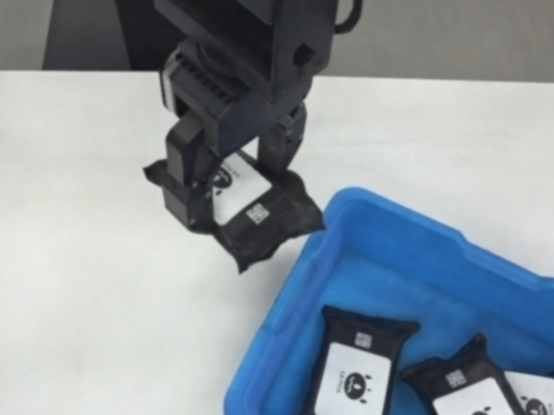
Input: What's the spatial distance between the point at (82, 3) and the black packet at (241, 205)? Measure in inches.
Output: 44.5 inches
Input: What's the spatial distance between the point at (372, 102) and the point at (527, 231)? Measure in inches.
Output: 8.8 inches
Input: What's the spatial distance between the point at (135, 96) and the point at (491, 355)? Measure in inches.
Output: 18.2 inches
